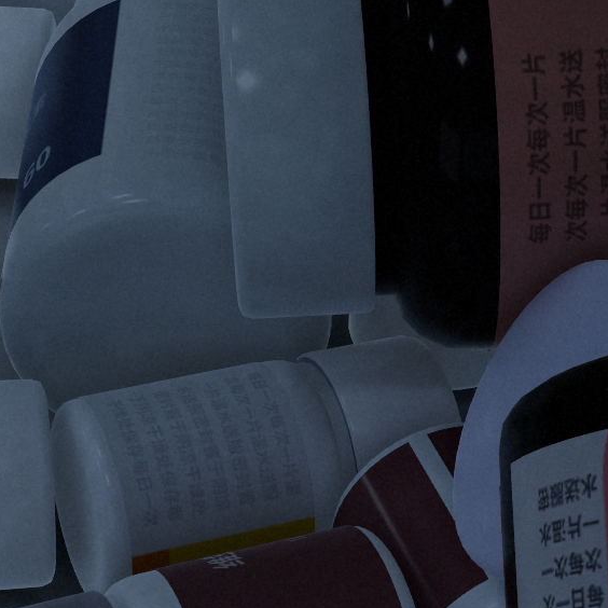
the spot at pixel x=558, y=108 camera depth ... 0.295 meters
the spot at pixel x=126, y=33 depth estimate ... 0.381 meters
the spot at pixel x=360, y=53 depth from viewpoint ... 0.301 meters
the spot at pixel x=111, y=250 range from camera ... 0.350 meters
